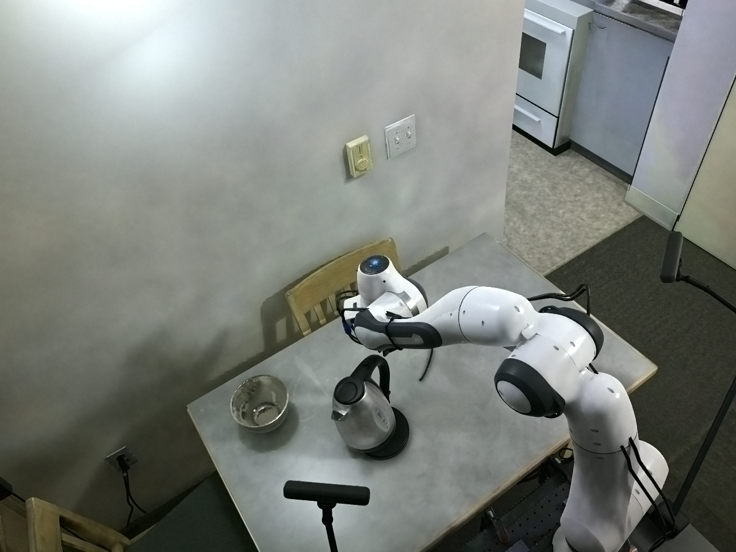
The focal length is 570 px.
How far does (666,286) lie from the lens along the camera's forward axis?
109.57 inches

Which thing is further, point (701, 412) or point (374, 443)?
point (701, 412)

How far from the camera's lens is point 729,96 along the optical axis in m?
2.42

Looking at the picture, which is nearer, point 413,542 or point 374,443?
point 413,542

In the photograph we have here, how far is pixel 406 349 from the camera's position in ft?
5.86

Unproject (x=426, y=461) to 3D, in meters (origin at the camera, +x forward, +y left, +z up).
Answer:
(1.538, -0.160, -0.505)

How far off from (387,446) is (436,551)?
0.79 metres

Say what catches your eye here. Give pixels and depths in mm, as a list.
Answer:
- bowl (262, 400): 1702 mm

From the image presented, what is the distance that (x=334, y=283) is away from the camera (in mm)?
1900

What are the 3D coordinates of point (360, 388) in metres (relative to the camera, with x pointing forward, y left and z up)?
(1.443, 0.018, -0.288)

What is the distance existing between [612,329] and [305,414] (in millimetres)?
1659

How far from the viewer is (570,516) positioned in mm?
1026

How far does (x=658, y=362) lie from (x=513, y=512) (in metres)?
1.42

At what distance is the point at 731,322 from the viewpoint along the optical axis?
2.61 meters

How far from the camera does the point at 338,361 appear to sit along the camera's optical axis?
1780mm

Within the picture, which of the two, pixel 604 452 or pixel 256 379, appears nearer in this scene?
pixel 604 452

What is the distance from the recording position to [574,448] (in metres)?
0.99

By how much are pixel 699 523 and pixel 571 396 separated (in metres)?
1.60
